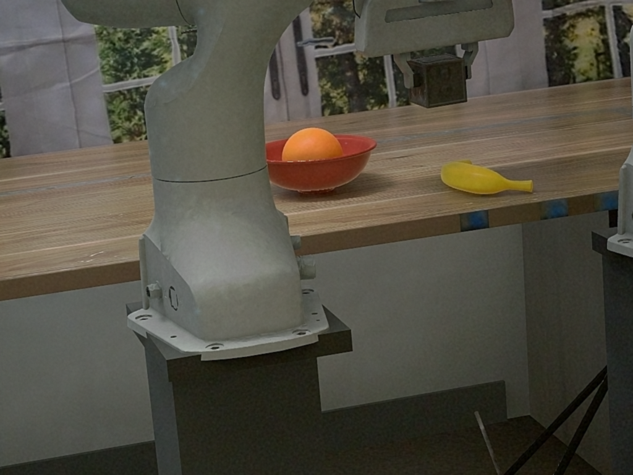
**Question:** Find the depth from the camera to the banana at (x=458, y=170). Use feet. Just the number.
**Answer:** 7.1

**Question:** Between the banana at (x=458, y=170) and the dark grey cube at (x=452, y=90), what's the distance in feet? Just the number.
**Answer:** 0.3

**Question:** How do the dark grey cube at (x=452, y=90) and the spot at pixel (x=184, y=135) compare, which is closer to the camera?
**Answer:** spot at pixel (x=184, y=135)

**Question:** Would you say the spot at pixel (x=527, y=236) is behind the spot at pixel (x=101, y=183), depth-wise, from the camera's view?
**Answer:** yes

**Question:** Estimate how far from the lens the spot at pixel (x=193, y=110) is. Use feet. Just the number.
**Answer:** 5.3

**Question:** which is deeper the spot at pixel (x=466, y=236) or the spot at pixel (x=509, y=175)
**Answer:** spot at pixel (x=466, y=236)

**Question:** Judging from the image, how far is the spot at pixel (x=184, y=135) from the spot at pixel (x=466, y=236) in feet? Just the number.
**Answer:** 7.1

